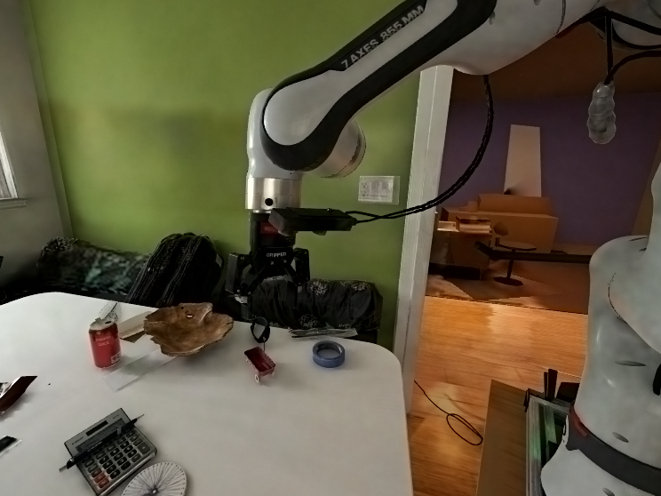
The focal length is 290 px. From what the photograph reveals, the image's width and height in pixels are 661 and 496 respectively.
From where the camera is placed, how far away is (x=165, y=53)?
1372mm

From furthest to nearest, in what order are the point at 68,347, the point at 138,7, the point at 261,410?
the point at 138,7 > the point at 68,347 > the point at 261,410

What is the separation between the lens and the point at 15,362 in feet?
2.328

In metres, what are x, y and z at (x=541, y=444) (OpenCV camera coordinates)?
(0.378, 0.362, 0.590)

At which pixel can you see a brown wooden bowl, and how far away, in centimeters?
(186,329), 90.5 centimeters

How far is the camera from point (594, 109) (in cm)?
35.6

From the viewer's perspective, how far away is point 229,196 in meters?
1.506

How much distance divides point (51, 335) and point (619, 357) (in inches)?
53.26

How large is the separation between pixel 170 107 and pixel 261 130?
1.533 m

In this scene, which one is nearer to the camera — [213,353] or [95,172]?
[213,353]

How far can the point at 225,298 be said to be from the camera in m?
1.411

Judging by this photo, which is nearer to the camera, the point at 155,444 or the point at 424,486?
the point at 155,444

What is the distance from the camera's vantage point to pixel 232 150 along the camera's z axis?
143.7 centimetres

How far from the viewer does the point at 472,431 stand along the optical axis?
1.513 meters

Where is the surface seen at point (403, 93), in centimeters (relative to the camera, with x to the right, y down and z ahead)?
(28.2, -65.3, 123.6)

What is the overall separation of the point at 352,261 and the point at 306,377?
30.33 inches

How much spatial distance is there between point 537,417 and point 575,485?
0.210 meters

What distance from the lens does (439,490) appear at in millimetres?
1230
